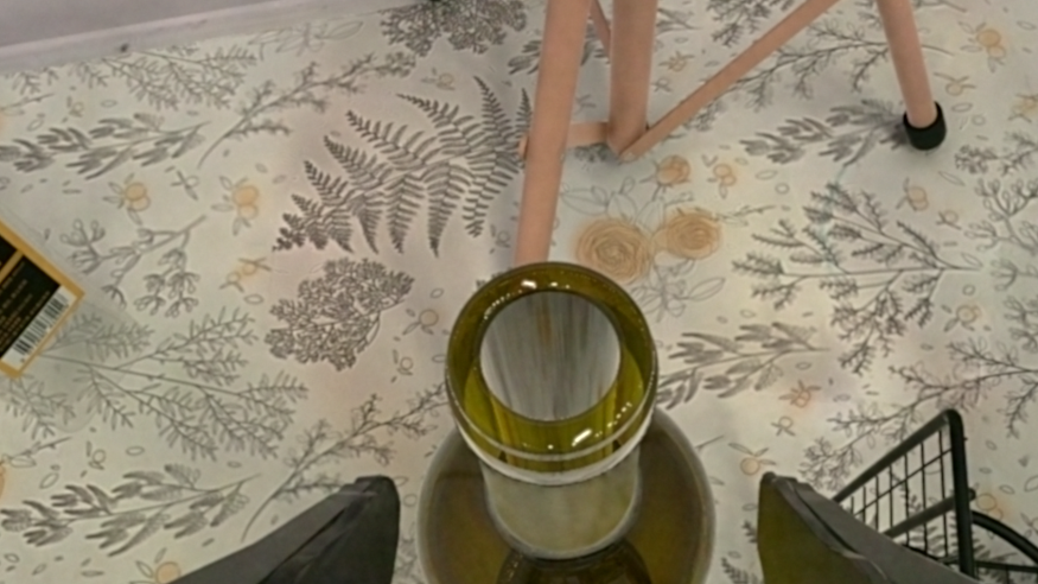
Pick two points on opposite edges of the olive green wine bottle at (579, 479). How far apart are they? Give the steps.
Physical size ≈ 6.6 cm
Edges: (435, 452), (715, 505)
Size in the image = √((715 − 435)² + (505 − 452)²) = 285 px
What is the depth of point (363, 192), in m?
0.46
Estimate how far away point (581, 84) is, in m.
0.49
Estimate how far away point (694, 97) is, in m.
0.40
